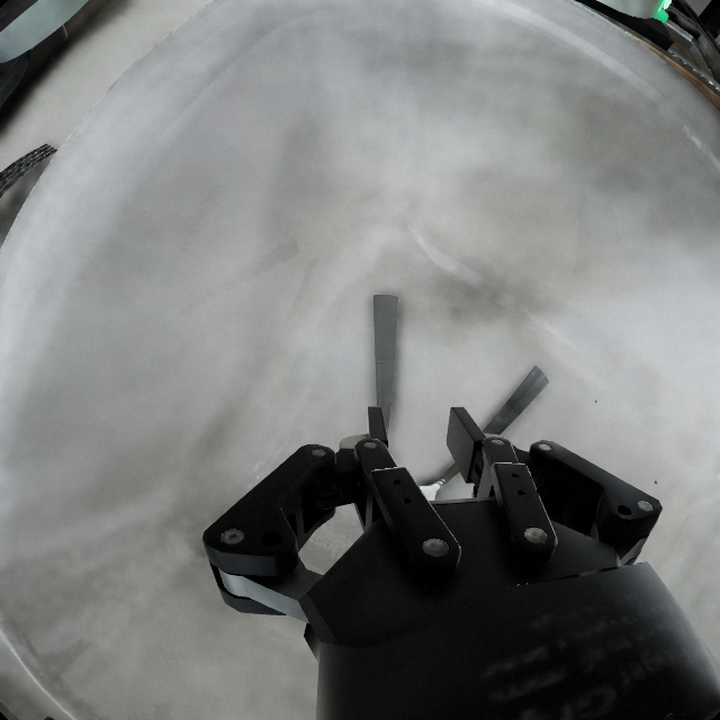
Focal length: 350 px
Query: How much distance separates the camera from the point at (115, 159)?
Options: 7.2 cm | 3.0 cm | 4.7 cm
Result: 7.2 cm
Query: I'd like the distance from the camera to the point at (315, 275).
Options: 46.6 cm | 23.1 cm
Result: 23.1 cm
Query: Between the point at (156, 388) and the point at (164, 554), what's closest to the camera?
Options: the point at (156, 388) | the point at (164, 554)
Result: the point at (156, 388)
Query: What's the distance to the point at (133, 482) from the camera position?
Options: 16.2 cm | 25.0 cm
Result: 16.2 cm
